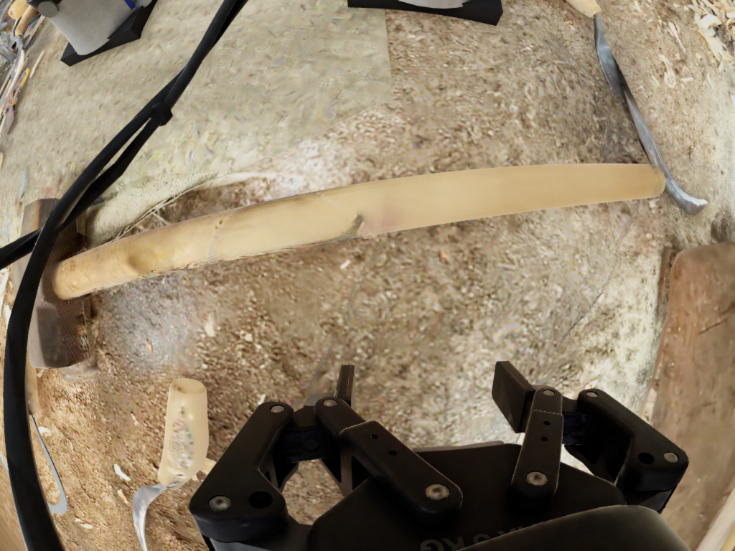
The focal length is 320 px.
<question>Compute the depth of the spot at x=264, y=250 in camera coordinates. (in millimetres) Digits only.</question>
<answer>223</answer>
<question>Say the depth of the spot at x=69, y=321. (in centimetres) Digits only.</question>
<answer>23.5</answer>
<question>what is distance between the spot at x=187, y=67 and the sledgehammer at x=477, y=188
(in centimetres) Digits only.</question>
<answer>19.7</answer>
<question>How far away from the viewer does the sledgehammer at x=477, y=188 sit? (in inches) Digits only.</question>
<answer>8.6</answer>
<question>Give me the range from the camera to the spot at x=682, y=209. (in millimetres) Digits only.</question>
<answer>272</answer>
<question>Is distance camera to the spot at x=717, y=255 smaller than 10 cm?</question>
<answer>No</answer>
